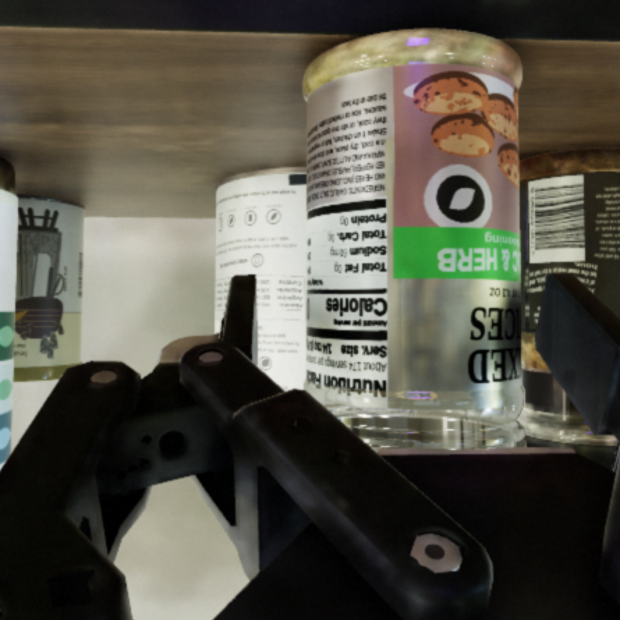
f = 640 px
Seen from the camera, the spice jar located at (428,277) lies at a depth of 0.140 meters.
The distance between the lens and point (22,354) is 0.341 meters.
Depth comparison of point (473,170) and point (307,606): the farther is point (473,170).
